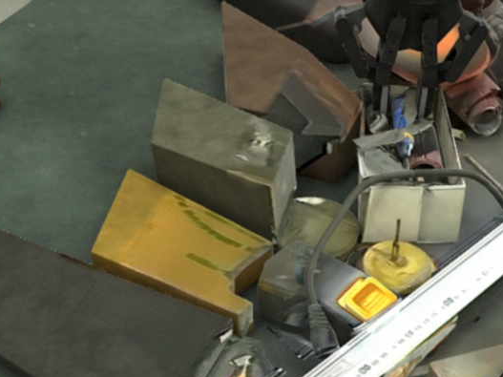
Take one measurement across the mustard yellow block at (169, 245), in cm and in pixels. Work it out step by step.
Physical span ≈ 13.0 cm
Edges: (107, 214), (248, 285)
Apparent span = sqrt((248 - 107)^2 + (285 - 214)^2) = 158 px
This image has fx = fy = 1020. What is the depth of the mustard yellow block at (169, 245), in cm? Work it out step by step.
Depth = focal length * physical span / apparent span = 1020 * 13.0 / 158 = 83.9 cm
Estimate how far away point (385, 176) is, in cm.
80.6
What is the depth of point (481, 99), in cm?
97.4
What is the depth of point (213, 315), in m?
0.742
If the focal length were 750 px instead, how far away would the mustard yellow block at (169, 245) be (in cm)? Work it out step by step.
Depth = focal length * physical span / apparent span = 750 * 13.0 / 158 = 61.7 cm
